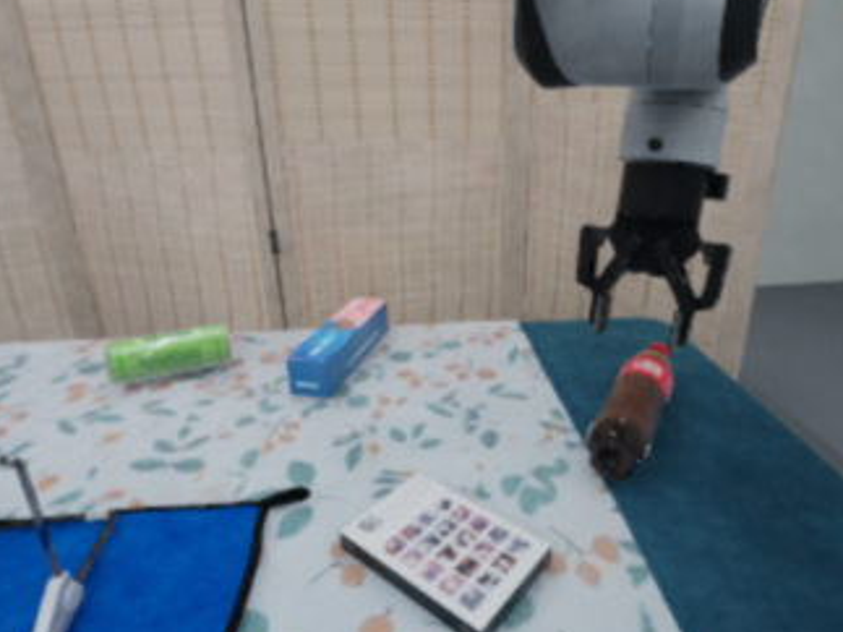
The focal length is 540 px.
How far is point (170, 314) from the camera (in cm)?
111.8
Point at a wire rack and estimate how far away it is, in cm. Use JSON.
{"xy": [71, 596], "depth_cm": 37.7}
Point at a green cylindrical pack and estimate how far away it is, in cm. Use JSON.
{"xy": [163, 348], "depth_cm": 69.0}
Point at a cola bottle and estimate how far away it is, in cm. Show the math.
Pixel: (606, 453)
Edges: (608, 397), (657, 422)
Size in the image = √((657 − 608)² + (422 − 397)²) = 55 px
Real size ≈ 5.3 cm
Distance = focal length × real size ÷ size in the image = 540 × 5.3 ÷ 55 = 52.0 cm
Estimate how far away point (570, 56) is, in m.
0.406
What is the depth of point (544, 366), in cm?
74.3
